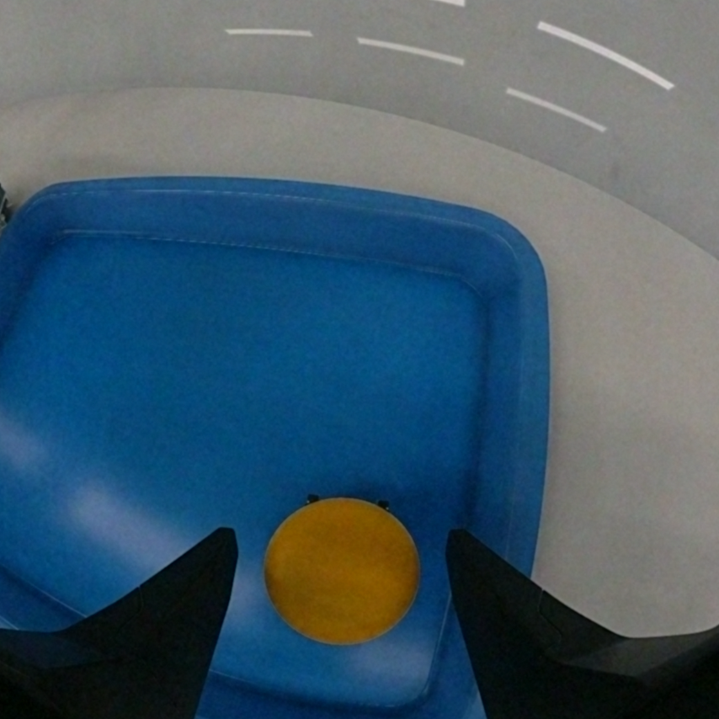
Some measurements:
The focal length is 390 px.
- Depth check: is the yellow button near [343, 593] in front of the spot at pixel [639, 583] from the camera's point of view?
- Yes.
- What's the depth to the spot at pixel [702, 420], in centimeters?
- 18.2 centimeters from the camera.
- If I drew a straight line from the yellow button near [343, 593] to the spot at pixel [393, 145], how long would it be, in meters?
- The distance is about 0.268 meters.
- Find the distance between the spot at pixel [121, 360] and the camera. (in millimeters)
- Looks like 184 millimeters.
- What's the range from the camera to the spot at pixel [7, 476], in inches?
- It's roughly 6.1 inches from the lens.
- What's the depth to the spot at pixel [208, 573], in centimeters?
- Estimated at 7.5 centimeters.
